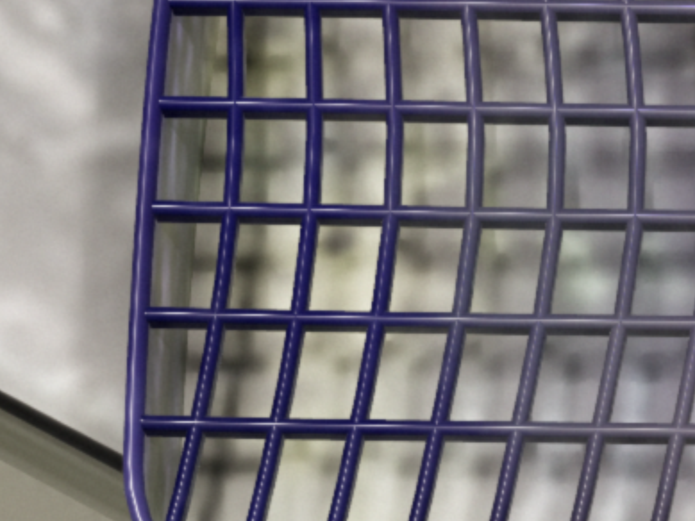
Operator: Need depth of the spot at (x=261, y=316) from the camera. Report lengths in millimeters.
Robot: 466 mm.
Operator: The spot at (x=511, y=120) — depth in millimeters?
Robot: 474 mm.
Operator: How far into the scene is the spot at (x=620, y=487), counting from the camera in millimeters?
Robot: 495 mm.
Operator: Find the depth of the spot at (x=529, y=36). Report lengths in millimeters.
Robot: 519 mm.
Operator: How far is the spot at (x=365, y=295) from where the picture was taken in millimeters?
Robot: 508 mm.
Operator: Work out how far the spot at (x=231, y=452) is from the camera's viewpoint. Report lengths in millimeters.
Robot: 502 mm.
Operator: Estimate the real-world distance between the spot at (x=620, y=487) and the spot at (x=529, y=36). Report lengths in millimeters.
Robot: 65 mm.
